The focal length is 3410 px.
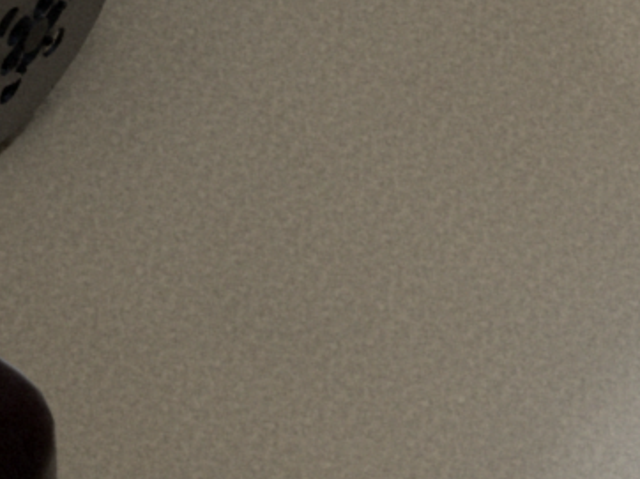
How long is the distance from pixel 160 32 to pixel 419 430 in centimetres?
30.8

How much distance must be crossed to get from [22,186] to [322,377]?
0.216 m

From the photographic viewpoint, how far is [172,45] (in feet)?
6.814

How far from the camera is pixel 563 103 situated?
6.801 feet

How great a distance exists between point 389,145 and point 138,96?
0.507 ft

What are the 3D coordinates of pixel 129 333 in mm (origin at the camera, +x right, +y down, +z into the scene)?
(-111, 54, 1978)

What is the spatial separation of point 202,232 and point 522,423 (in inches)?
8.74

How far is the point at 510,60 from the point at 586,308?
175 millimetres

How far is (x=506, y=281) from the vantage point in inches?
79.14

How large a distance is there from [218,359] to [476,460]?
0.161 metres

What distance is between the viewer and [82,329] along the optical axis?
6.489ft

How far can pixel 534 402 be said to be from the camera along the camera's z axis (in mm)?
1972

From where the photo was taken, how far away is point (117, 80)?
2062 mm

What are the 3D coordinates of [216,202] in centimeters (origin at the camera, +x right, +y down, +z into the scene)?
(-6.1, -2.2, 202.5)

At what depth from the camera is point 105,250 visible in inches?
78.92

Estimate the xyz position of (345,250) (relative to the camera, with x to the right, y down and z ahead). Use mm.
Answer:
(15, 6, 2014)

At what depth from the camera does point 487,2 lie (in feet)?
6.908

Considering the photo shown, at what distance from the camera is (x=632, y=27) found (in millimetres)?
2103
